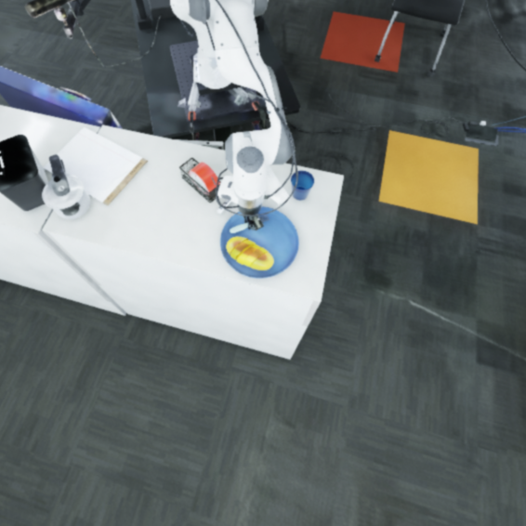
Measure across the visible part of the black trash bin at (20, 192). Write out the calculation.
True size ≈ 16.0 cm
Edges: (16, 205), (43, 168)
Size in the image = sqrt((43 - 16)^2 + (205 - 168)^2) = 46 px
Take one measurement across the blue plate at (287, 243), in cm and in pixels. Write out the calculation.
True size ≈ 24.5 cm
Edges: (221, 248), (299, 241)
Size in the image = sqrt((299 - 221)^2 + (248 - 241)^2) = 78 px
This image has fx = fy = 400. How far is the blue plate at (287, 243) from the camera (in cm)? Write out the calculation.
Depth = focal length * true size / size in the image = 400 * 24.5 / 78 = 125.6 cm
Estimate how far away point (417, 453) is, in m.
1.884
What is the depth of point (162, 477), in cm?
185.5
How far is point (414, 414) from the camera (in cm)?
196.6
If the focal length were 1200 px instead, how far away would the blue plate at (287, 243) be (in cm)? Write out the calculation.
Depth = focal length * true size / size in the image = 1200 * 24.5 / 78 = 376.9 cm
